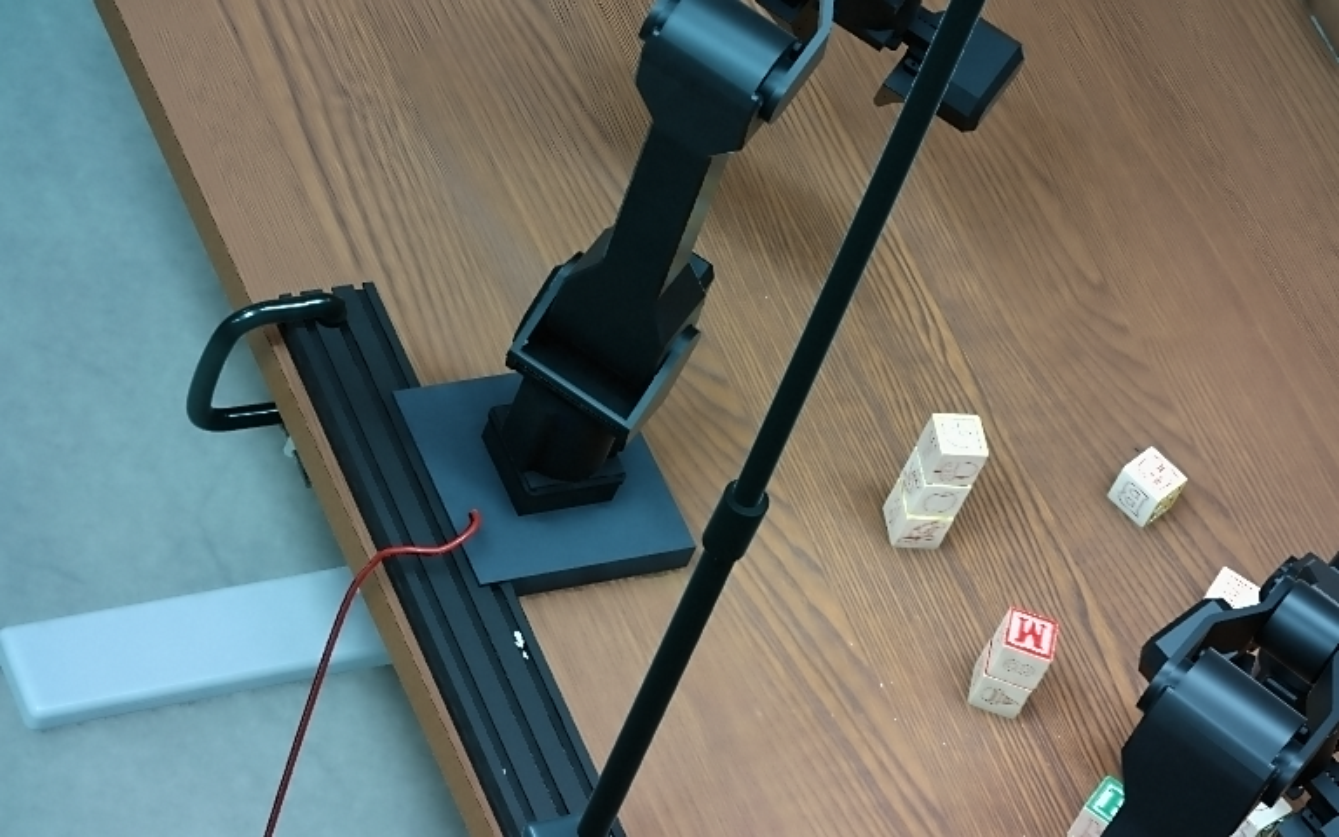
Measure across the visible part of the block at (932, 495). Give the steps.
Actual size ≈ 4.1 cm
Edges: (901, 472), (956, 513)
Apparent size = sqrt((956 - 901)^2 + (513 - 472)^2) = 69 px
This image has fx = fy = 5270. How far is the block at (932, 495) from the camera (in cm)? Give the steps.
Distance = focal length * actual size / apparent size = 5270 * 4.1 / 69 = 313.1 cm
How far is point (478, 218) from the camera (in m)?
3.188
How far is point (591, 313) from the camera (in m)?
2.940
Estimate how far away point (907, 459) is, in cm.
317.0
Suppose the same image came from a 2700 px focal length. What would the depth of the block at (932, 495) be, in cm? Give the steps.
Distance = focal length * actual size / apparent size = 2700 * 4.1 / 69 = 160.4 cm
